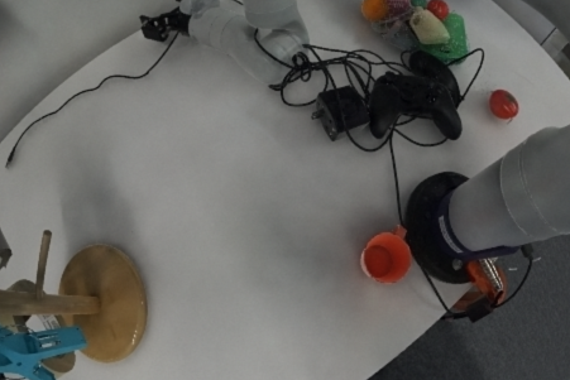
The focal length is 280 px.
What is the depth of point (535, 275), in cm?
115.8
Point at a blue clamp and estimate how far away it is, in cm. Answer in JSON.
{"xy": [70, 338], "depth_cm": 15.6}
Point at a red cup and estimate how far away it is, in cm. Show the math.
Location: (384, 253)
Endpoints: (377, 234), (398, 280)
Span in pixels = √((398 − 377)² + (280 − 234)²) = 51 px
Actual span ≈ 5.9 cm
Distance = focal length × actual span / span in pixels = 280 × 5.9 / 51 = 32.4 cm
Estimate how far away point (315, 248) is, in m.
0.349
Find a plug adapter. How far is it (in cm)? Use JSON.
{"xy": [331, 109], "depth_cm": 34.2}
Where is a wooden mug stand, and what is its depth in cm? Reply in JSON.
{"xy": [118, 292], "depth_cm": 29.5}
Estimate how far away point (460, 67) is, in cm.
46.4
